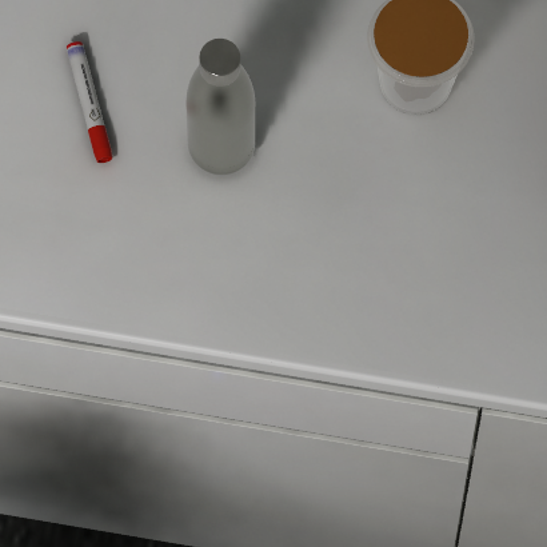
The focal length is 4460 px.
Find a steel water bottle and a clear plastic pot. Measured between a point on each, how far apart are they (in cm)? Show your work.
Steel water bottle: pixel (230, 128), depth ≈ 446.4 cm
Clear plastic pot: pixel (430, 63), depth ≈ 447.6 cm
Offset across the image ≈ 21.2 cm
Depth offset = 447.6 − 446.4 = 1.2 cm
Total distance = √(offset across the image² + depth offset²) = √(21.2² + 1.2²) = 21.2 cm
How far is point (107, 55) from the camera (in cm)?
465.1
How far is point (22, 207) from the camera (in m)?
4.596
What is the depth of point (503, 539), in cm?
495.8
